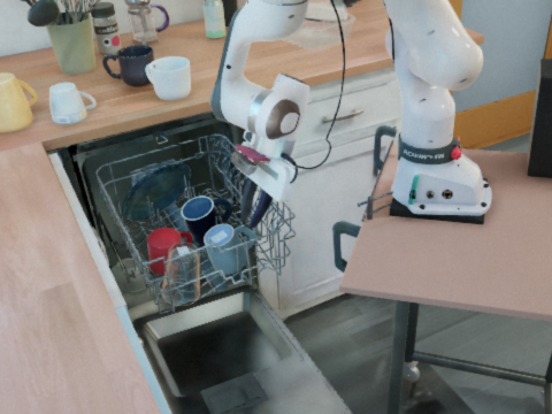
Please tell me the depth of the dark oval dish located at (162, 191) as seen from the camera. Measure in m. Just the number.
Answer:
1.7
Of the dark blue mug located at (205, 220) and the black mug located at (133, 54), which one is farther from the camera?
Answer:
black mug
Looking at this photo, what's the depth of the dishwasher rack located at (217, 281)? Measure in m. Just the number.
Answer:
1.5
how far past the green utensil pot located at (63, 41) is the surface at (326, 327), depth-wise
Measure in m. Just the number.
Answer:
0.4
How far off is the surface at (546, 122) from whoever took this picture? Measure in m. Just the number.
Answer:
1.4
